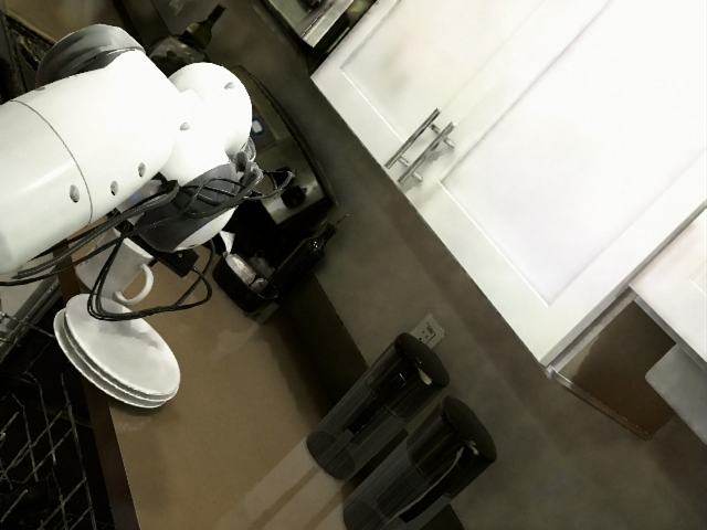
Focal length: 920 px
Q: The water pitcher seen at (382, 412) — depth, in m? Tell me briefly.
A: Roughly 1.57 meters.
Q: Estimate how far from the lens point (128, 251) is. [m] Tell me briefly.
A: About 1.43 meters from the camera.
Q: Give me the direct distance from the water pitcher seen at (382, 412) to point (45, 11). [m] Tell me briefly.
A: That's roughly 1.75 meters.
Q: Estimate how far from the lens the white plate seen at (139, 360) is. [m] Tell me briefly.
A: Its depth is about 1.36 meters.
Q: The dishwasher rack seen at (50, 497) and point (304, 133): which of them is farther from the lens? Tell me briefly.
A: Farther: point (304, 133)
Q: Going by depth from the camera, is point (45, 11) the nearer one relative to point (183, 198)?
A: no
